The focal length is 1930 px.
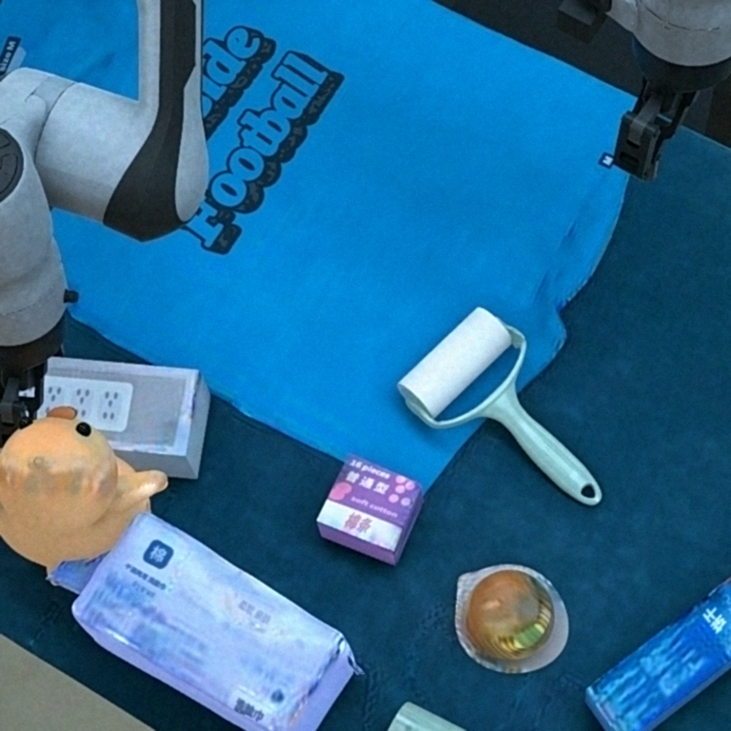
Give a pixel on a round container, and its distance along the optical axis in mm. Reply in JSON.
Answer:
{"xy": [490, 602], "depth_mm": 1577}

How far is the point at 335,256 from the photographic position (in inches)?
68.73

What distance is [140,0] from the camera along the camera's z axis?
1372 millimetres

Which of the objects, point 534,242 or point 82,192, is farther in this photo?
point 534,242

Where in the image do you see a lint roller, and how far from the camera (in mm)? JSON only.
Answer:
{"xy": [492, 336], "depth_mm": 1664}

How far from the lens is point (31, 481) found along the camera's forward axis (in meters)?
1.468

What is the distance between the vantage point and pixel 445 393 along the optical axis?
1655 mm

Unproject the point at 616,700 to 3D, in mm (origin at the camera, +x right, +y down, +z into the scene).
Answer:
(200, 266, 1540)

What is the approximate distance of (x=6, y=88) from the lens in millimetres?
1433

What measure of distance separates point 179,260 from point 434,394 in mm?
278

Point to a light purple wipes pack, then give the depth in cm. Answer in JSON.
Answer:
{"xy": [167, 613], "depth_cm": 152.6}

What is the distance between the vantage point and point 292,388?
1702mm

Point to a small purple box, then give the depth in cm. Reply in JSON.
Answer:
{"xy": [350, 514], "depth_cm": 161.2}

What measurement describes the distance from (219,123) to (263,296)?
0.183 meters

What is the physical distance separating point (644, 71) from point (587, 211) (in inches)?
16.61

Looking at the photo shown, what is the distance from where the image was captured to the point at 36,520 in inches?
58.82

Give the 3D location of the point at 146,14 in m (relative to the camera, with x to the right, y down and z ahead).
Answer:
(-0.156, -0.249, 1.374)

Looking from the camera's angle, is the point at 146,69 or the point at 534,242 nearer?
the point at 146,69

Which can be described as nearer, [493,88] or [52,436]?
[52,436]

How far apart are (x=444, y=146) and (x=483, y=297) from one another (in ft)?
0.510

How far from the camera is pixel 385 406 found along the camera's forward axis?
66.54 inches
